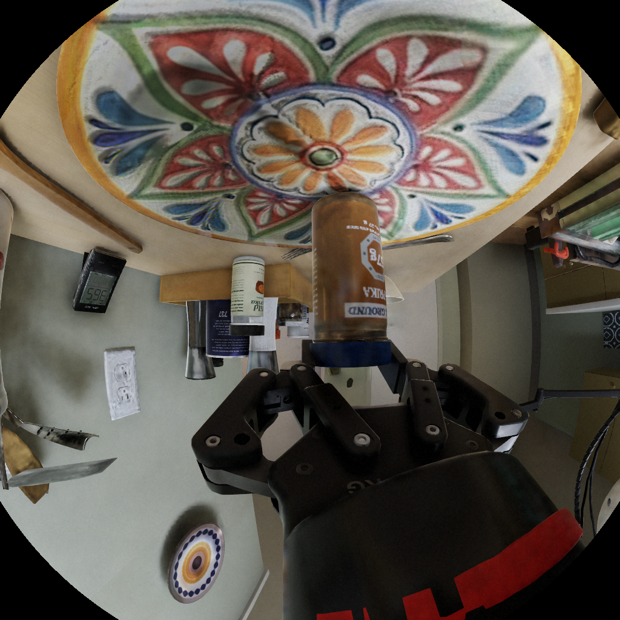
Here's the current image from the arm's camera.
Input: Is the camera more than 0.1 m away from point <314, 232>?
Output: Yes.
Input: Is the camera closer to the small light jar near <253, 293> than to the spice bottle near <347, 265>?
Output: No.
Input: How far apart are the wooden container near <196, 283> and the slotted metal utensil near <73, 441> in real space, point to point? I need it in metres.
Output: 0.321
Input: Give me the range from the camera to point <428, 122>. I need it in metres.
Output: 0.085
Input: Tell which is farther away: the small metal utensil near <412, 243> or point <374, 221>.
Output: small metal utensil near <412, 243>
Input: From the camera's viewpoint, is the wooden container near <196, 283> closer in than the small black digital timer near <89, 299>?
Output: No.
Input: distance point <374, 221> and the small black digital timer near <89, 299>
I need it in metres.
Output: 0.353
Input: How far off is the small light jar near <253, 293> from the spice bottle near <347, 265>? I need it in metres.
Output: 0.215
